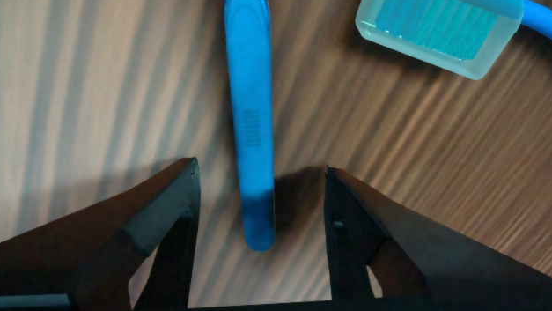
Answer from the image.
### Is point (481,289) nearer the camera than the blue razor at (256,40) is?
Yes

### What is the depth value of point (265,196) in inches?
About 5.2 in

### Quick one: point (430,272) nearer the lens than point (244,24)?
Yes

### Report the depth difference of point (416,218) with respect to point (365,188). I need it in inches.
About -0.9 in

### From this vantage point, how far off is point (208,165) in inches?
About 5.6 in

